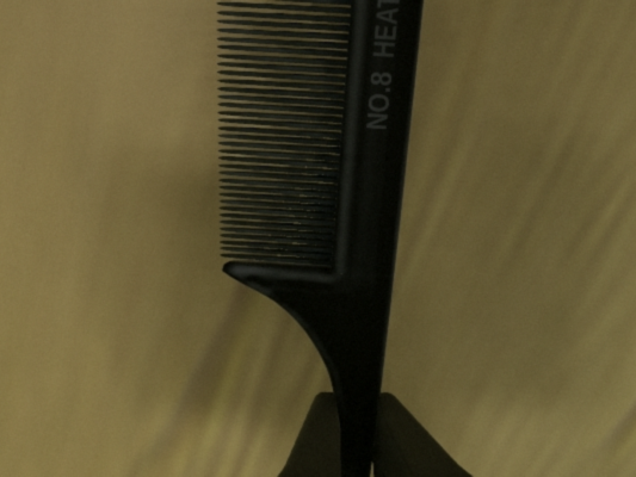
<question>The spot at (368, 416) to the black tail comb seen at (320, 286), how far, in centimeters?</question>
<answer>Approximately 3 centimetres.</answer>
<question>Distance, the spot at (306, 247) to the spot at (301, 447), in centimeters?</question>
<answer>Approximately 3 centimetres.</answer>
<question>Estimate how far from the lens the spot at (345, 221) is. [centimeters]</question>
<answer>Approximately 11 centimetres.</answer>
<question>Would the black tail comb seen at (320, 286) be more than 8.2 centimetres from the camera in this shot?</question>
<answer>Yes.</answer>
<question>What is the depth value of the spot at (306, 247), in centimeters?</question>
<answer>Approximately 12 centimetres.</answer>
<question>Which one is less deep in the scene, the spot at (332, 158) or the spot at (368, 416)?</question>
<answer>The spot at (332, 158).</answer>
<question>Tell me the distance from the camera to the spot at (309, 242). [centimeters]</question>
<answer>Approximately 12 centimetres.</answer>
